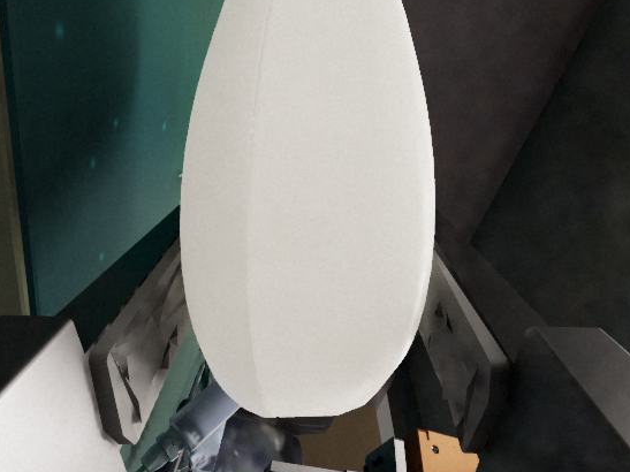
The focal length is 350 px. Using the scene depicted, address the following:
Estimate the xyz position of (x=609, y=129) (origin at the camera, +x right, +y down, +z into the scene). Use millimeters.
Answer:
(440, -160, 530)

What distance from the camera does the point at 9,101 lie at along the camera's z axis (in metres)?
0.079

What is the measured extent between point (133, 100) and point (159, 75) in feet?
0.080

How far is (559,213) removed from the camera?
0.589 m

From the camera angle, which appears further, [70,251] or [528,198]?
[528,198]

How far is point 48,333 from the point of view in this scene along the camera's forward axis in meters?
0.032

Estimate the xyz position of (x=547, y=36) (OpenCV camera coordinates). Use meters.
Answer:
(0.417, -0.360, 0.629)

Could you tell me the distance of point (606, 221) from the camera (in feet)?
1.648

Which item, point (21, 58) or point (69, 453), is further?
point (21, 58)

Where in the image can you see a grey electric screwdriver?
[212,405]

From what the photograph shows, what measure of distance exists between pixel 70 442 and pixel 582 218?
0.667 metres

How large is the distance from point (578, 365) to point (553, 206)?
69.3 centimetres

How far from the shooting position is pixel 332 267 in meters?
0.043

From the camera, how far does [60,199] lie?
0.105m

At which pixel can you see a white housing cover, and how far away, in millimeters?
(204, 272), 43 millimeters

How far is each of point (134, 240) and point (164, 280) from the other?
137 mm

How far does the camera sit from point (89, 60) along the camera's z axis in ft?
0.329

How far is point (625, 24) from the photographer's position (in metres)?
0.544

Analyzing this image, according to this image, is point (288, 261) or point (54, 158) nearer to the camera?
point (288, 261)
